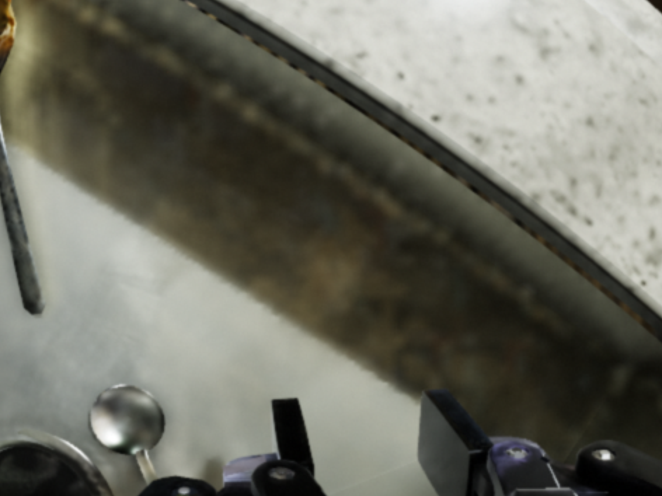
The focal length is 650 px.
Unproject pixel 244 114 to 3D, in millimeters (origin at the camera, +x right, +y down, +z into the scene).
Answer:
(-45, -71, 335)

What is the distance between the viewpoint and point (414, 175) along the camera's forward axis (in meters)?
0.256

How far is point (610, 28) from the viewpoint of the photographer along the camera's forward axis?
0.197 meters

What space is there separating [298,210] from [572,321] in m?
0.167

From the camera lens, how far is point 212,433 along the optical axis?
34.8 centimetres

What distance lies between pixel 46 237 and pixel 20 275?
0.025 m

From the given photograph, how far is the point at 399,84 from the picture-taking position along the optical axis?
190 mm

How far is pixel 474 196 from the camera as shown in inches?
8.64

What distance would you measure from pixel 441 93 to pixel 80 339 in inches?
9.55

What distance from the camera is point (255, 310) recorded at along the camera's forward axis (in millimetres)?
345

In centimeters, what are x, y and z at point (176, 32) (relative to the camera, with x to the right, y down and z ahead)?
(-6.5, -9.4, 26.4)

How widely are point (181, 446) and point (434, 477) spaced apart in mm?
227

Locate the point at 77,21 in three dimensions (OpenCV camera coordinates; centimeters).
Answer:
(-13.4, -12.5, 31.9)

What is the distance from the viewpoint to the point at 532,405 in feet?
1.212

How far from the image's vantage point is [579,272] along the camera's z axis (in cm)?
22.1

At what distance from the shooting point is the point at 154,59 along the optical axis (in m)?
0.326
